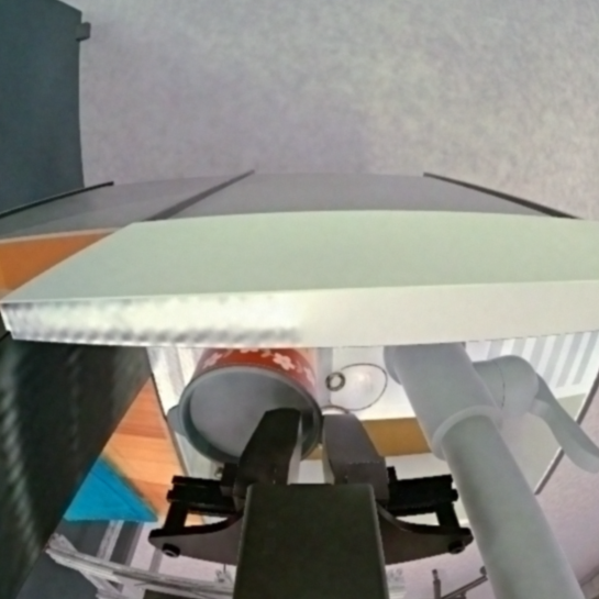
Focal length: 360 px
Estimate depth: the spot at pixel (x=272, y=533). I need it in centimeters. 5.9 cm from the camera.
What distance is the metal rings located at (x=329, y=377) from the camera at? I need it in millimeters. About 205 mm.
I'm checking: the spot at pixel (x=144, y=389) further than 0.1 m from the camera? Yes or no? Yes
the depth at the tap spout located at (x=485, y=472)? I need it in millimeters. The camera is 104 mm from the tap spout located at (x=485, y=472).
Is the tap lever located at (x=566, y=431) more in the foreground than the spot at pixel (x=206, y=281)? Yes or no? No
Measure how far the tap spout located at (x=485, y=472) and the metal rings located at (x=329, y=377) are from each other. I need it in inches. About 4.5 in apart.
